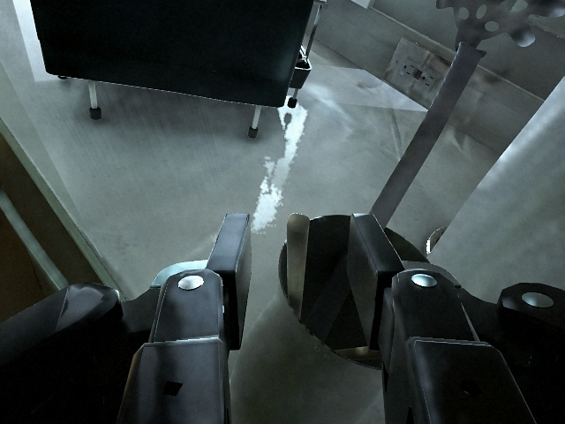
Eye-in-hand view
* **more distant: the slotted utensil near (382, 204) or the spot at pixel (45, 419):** the slotted utensil near (382, 204)
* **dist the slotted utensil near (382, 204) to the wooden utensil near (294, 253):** 3 inches
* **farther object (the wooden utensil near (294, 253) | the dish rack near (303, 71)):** the dish rack
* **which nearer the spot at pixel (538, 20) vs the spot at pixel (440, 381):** the spot at pixel (440, 381)
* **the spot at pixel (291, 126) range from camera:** 22 inches
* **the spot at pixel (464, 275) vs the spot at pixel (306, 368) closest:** the spot at pixel (306, 368)
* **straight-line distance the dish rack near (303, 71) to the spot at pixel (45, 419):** 20 inches
